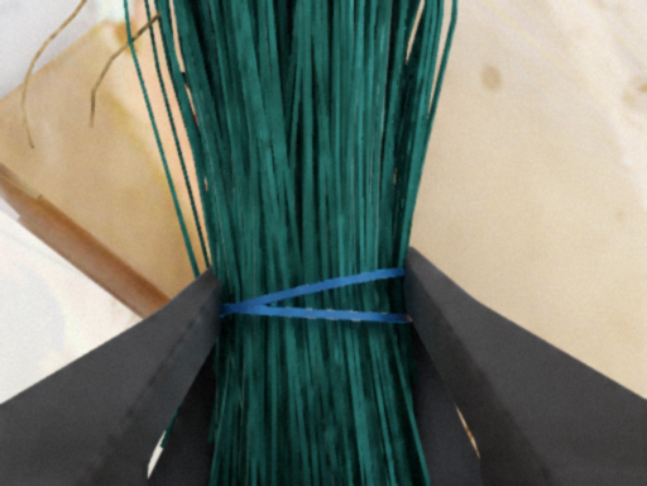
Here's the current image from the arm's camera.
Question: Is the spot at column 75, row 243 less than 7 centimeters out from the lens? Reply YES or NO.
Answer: NO

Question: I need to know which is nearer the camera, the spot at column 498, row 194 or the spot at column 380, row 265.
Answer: spot at column 380, row 265

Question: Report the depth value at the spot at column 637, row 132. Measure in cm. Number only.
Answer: 19.0

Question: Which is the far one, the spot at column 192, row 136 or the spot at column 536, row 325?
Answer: spot at column 536, row 325

